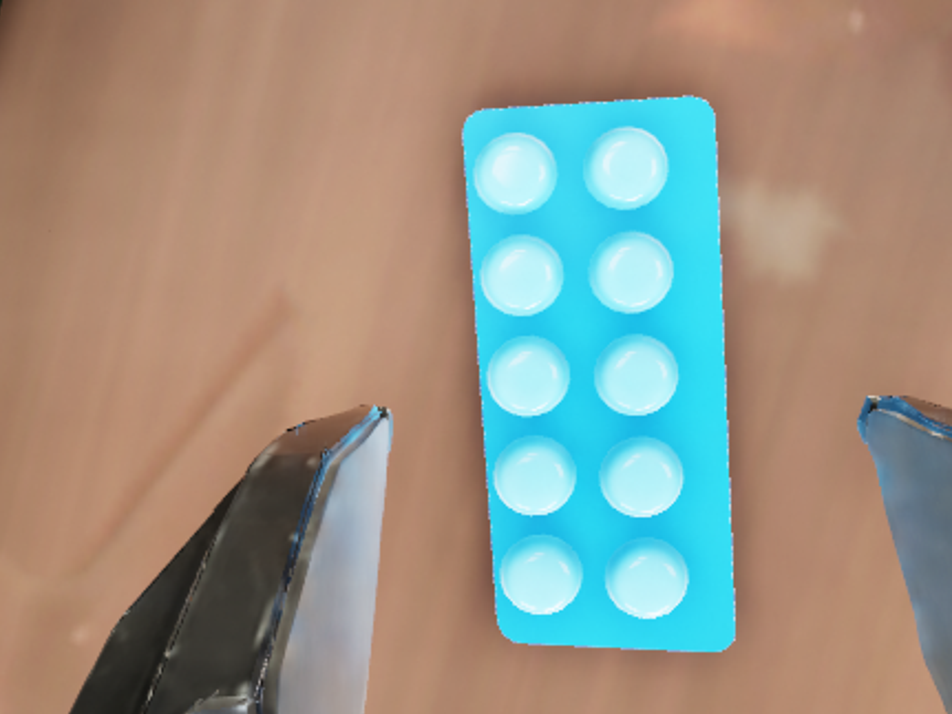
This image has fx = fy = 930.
* **the blue blister pack located at (595, 191) maximum length:** 9.1 centimetres
* **the blue blister pack located at (595, 191) aperture needed:** 4.1 centimetres
* **the blue blister pack located at (595, 191) depth value:** 15.2 centimetres
